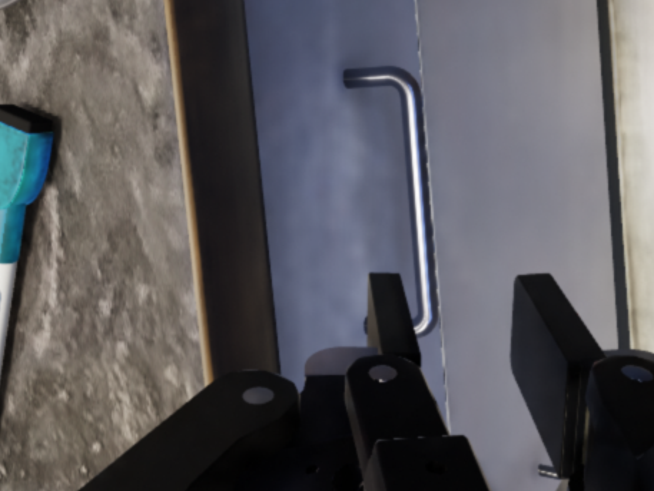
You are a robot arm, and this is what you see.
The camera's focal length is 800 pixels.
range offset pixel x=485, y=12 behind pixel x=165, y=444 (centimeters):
38.8
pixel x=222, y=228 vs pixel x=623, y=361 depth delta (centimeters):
9.7
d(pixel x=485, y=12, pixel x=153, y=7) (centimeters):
33.0
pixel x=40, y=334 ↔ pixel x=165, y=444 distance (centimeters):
15.6
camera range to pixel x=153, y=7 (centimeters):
20.6
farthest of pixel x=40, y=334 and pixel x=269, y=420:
pixel x=40, y=334
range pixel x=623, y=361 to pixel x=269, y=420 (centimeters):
5.5
